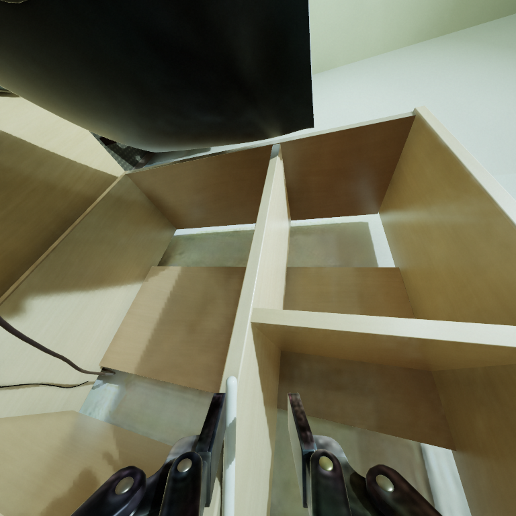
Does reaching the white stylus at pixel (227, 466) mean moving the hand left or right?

left

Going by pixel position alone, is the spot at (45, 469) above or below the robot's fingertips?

below

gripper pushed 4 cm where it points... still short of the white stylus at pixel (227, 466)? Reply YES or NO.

NO

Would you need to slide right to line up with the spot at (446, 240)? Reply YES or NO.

YES

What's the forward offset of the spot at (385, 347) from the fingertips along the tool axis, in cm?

8.8 cm

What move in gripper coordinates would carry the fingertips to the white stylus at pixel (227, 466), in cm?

2.1 cm left, 5.5 cm down, 2.0 cm forward

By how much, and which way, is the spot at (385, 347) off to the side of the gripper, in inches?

5.6 in right

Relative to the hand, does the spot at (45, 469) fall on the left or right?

left

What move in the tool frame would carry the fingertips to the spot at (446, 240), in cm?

28.1 cm right, 12.9 cm up, 14.4 cm forward

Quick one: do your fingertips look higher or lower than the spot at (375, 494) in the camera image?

higher

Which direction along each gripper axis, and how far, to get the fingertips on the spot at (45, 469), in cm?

25.8 cm left, 15.7 cm down, 11.4 cm forward

